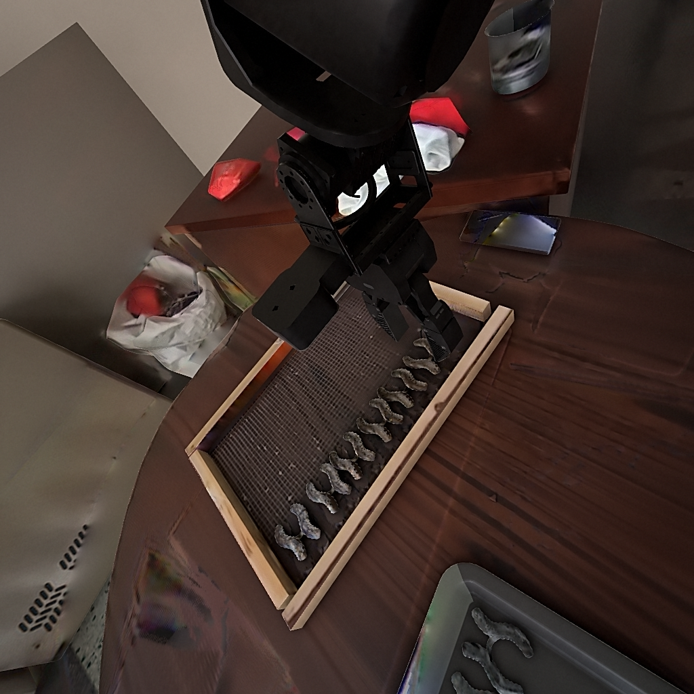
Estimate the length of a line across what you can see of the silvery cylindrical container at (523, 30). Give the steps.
True size ≈ 9.9 cm
Edge pixels: (488, 47), (549, 47)
Apparent size = 549 - 488 = 61 px
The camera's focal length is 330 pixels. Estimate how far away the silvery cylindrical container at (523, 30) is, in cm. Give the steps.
Depth = focal length × true size / apparent size = 330 × 9.9 / 61 = 53.6 cm
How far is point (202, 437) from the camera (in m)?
0.53
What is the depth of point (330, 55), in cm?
14.2
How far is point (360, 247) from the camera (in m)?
0.27
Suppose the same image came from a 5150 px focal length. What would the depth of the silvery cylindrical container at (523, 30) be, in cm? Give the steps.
Depth = focal length × true size / apparent size = 5150 × 9.9 / 61 = 835.8 cm
